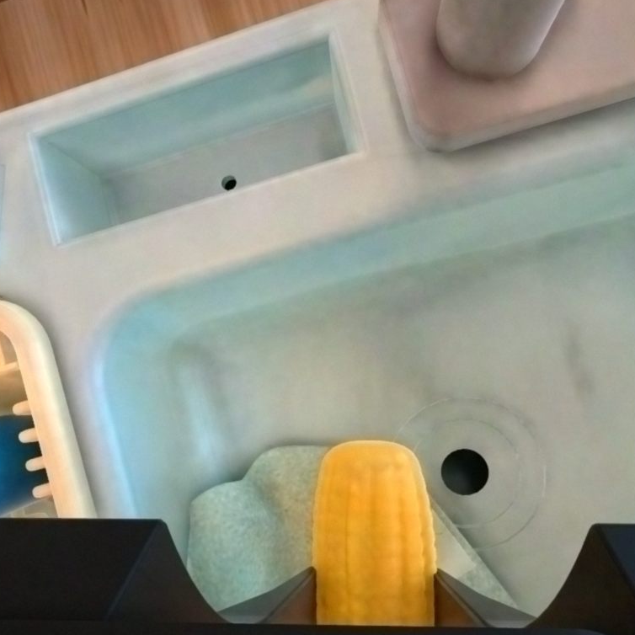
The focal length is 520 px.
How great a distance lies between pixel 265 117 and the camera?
194 millimetres

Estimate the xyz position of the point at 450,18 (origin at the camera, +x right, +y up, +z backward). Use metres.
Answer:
(0.033, 0.073, -0.131)

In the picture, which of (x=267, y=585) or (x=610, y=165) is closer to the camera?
(x=610, y=165)

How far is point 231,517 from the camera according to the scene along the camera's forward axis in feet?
0.603

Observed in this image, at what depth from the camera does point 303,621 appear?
0.395ft

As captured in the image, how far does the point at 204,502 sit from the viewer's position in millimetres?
185

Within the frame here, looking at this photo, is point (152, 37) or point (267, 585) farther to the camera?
point (152, 37)

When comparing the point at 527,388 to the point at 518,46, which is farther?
the point at 527,388

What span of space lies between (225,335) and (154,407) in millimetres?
39

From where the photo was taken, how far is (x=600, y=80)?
0.457ft

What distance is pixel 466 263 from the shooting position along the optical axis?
0.655ft

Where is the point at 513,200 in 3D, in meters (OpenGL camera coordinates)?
(0.060, 0.035, -0.159)

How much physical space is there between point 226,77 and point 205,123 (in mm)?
24

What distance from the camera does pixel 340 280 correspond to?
19.1cm

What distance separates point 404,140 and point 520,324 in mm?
89

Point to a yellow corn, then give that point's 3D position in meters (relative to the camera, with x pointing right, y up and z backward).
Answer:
[380,509], at (0.016, -0.050, -0.134)

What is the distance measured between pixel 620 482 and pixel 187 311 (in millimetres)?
173

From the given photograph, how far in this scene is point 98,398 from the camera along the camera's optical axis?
161 mm
